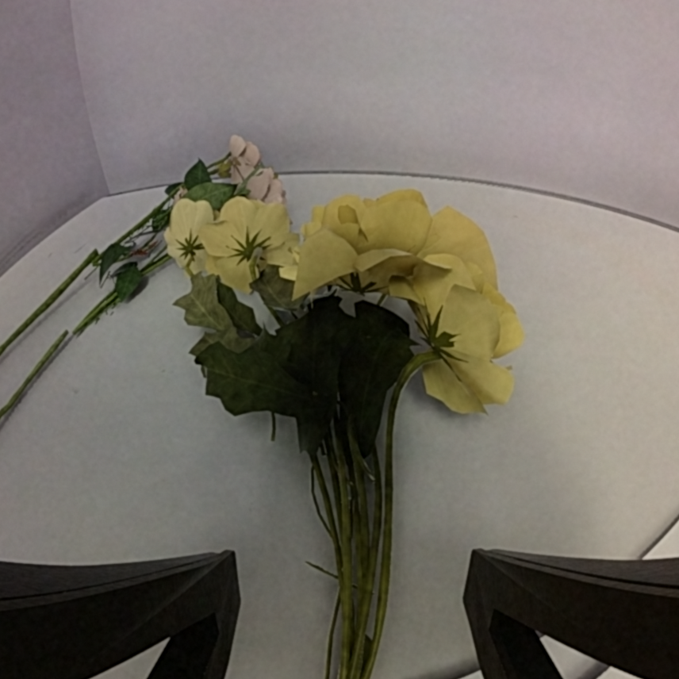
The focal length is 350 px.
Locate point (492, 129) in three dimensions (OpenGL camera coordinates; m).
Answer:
(0.192, 0.266, -0.355)

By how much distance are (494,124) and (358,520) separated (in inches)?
17.87

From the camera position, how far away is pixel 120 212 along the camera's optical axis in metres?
0.398

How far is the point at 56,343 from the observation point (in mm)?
188

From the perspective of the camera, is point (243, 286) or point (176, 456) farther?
point (243, 286)

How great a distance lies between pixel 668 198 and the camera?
325mm

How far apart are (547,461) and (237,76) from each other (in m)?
0.519

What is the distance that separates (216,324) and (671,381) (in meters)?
0.277

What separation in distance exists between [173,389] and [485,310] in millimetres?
151

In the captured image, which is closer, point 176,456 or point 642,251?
point 176,456

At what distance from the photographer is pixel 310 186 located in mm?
382

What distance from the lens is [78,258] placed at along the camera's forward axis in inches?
11.94

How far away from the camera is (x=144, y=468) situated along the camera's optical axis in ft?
0.436

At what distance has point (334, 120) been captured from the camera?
0.390 m

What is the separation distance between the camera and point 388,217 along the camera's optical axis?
4.49 inches

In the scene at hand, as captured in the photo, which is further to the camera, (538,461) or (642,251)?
(642,251)

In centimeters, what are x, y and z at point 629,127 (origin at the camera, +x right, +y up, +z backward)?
(38.3, 28.7, -28.6)
